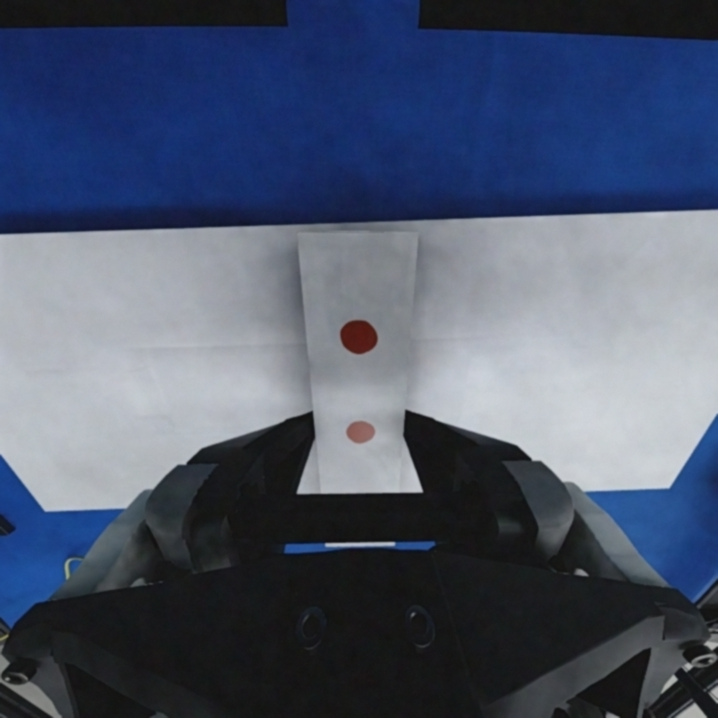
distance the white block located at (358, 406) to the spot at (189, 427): 14 cm
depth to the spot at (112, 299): 14 cm
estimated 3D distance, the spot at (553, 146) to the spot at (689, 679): 62 cm
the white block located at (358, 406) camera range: 13 cm
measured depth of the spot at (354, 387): 13 cm
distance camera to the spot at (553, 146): 13 cm
